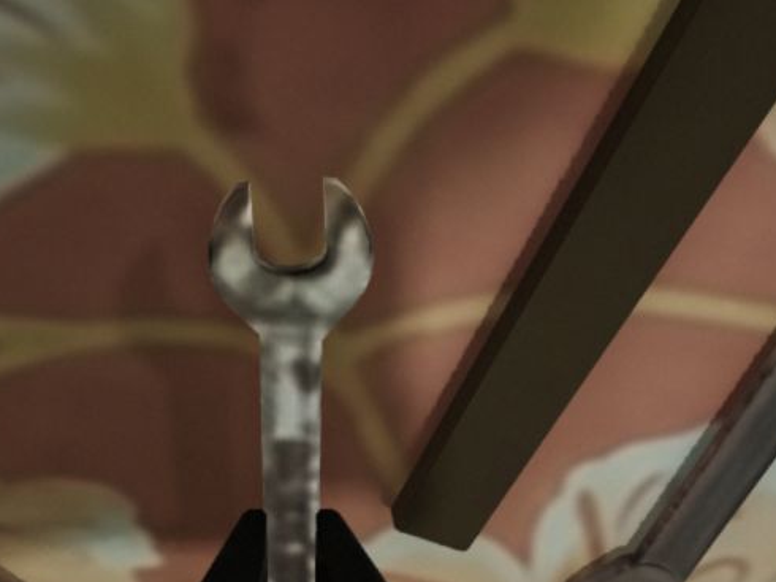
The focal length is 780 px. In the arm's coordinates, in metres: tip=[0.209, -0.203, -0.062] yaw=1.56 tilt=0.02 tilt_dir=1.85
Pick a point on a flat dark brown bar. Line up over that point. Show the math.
Flat dark brown bar: at (596, 291)
Spot straight below the gripper: (289, 493)
Error right in the picture ≈ 0.041 m
Error up in the picture ≈ 0.037 m
Picture right, in the arm's axes = (cos(yaw), sin(yaw)) = (cos(1.56), sin(1.56)) = (0.011, 1.000)
Picture up, in the arm's axes = (-sin(yaw), cos(yaw)) = (-1.000, 0.011)
Move = error right × picture right + error up × picture up = 0.041 × (0.011, 1.000) + 0.037 × (-1.000, 0.011) = (-0.037, 0.041) m
Goal = tip + move = (0.209, -0.203) + (-0.037, 0.041) = (0.172, -0.162) m
Length of the move = √((-0.037)² + 0.041²) = 0.055 m
Already lined up (within 0.02 m)? 0.055 ≥ 0.02, so no
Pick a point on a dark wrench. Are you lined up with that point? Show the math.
Dark wrench: at (722, 476)
Spot straight below the gripper: (289, 493)
Error right in the picture ≈ 0.067 m
Error up in the picture ≈ 0.005 m
Picture right, in the arm's axes = (cos(yaw), sin(yaw)) = (cos(1.56), sin(1.56)) = (0.011, 1.000)
Picture up, in the arm's axes = (-sin(yaw), cos(yaw)) = (-1.000, 0.011)
Move = error right × picture right + error up × picture up = 0.067 × (0.011, 1.000) + 0.005 × (-1.000, 0.011) = (-0.004, 0.067) m
Goal = tip + move = (0.209, -0.203) + (-0.004, 0.067) = (0.205, -0.136) m
Length of the move = √((-0.004)² + 0.067²) = 0.067 m
Lined up (within 0.02 m)? 0.067 ≥ 0.02, so no
